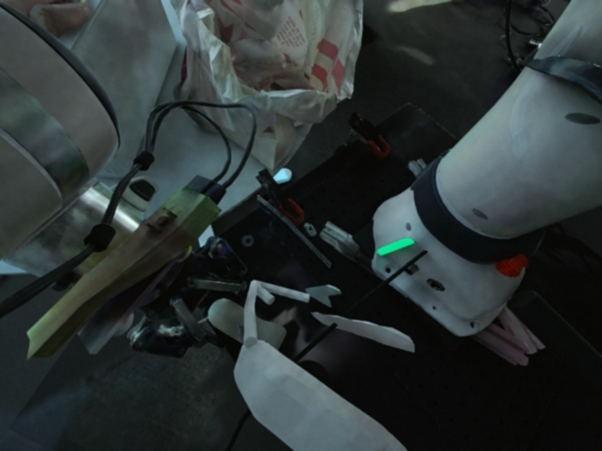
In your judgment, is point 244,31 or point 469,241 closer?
point 469,241

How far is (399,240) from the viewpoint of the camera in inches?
11.98

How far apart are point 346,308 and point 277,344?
0.111m

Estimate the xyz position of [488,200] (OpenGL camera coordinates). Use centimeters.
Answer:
(15.8, 2.1, -20.4)

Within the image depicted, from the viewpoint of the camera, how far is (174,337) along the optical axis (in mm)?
289

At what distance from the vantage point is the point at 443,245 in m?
0.271

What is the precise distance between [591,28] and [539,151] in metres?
0.069

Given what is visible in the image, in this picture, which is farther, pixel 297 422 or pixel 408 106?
pixel 408 106

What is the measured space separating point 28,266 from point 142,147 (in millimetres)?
332

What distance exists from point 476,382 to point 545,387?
102 millimetres

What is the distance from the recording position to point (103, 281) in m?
0.156

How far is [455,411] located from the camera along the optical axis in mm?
317

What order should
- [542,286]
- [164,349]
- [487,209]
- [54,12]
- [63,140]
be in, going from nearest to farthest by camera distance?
[63,140] → [487,209] → [164,349] → [54,12] → [542,286]

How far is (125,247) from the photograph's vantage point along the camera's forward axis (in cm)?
17.5

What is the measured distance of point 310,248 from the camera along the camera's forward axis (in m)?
0.373

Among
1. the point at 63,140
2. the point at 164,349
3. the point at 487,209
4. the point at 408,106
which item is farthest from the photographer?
the point at 408,106

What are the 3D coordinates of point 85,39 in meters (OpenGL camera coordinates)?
(-0.282, 0.243, -0.317)

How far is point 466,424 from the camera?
312 mm

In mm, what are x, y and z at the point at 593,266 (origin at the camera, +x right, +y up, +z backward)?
(529, -74, -439)

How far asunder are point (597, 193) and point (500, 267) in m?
0.102

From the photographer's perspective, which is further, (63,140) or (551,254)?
(551,254)

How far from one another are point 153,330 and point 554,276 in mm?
620

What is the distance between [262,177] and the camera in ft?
1.277
